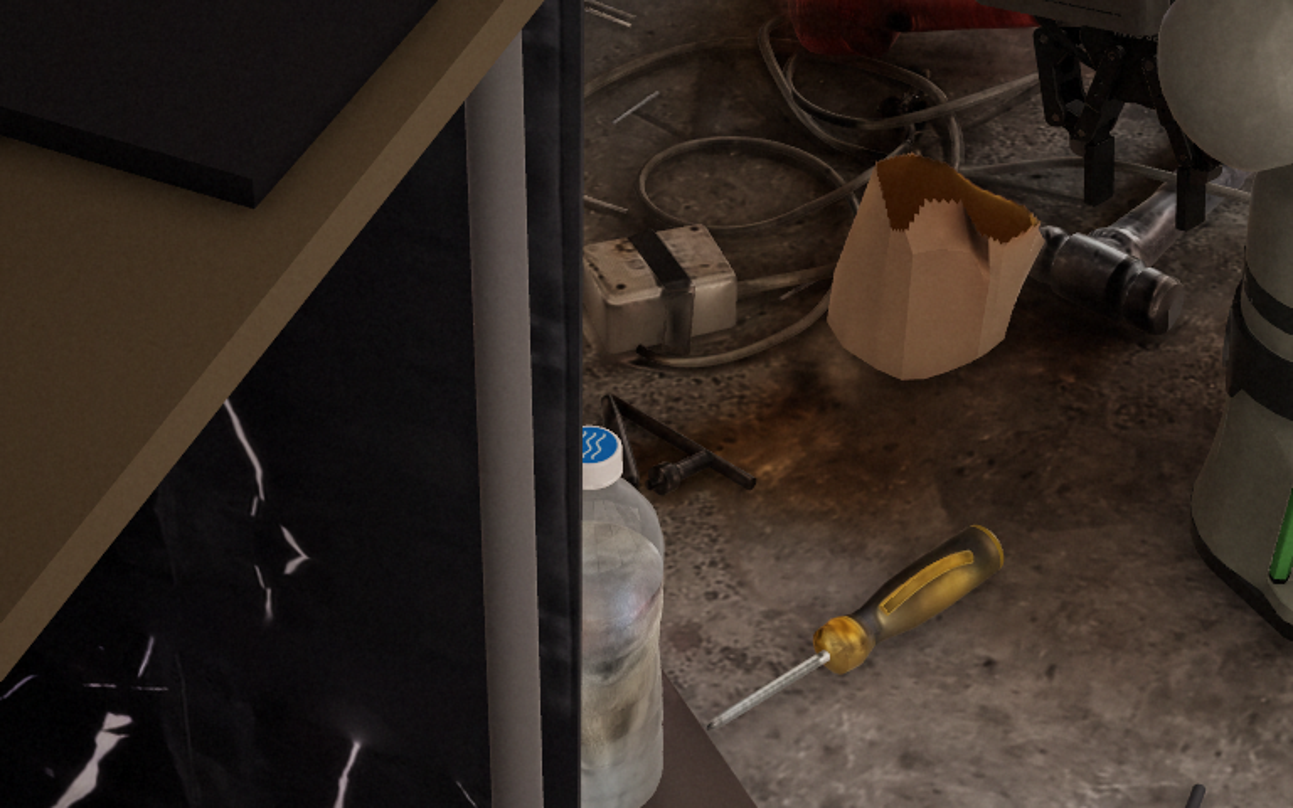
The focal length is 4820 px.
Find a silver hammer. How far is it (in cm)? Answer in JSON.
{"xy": [1095, 280], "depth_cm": 273.4}
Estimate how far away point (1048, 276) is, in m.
2.76
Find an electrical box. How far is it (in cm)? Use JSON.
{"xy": [665, 287], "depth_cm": 272.0}
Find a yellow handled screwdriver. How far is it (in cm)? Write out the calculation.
Pixel: (923, 595)
Edges: (839, 616), (866, 657)
Size in the image = sqrt((866 - 839)^2 + (657 - 616)^2) = 49 px
Real size ≈ 2.6 cm
Depth = focal length * real size / size in the image = 4820 * 2.6 / 49 = 255.8 cm
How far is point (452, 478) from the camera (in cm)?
187.0
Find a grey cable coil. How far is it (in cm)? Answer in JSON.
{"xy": [840, 184], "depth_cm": 284.5}
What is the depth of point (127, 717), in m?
2.05
